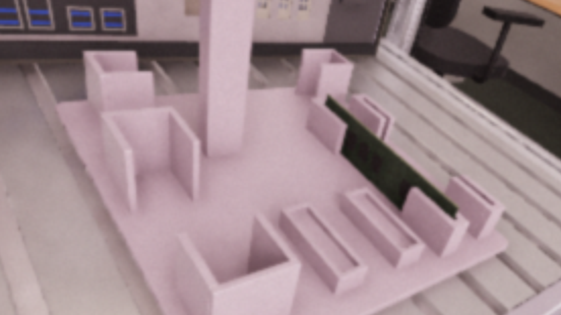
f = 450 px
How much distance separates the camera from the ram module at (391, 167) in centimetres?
28.2
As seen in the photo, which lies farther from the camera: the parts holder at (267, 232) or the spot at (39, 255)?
spot at (39, 255)
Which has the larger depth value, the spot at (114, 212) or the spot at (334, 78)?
spot at (334, 78)
